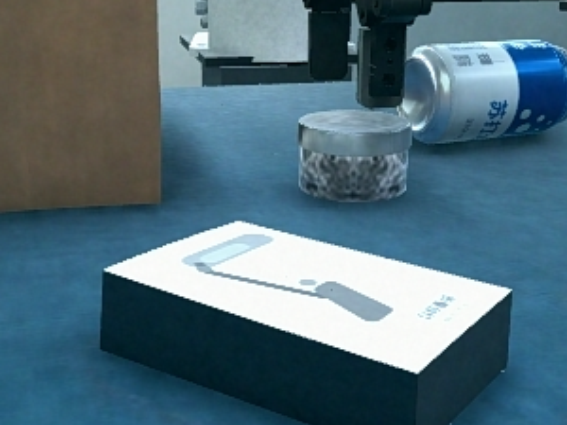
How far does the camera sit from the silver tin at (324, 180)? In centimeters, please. 46.6
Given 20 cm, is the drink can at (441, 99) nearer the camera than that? no
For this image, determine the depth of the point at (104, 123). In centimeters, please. 43.9
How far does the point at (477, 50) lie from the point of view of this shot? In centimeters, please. 57.6
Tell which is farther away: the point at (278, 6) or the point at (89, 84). point at (278, 6)
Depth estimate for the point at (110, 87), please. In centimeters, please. 43.4
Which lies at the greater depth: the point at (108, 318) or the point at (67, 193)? point at (67, 193)
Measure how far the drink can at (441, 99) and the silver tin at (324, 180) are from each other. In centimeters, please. 13.3
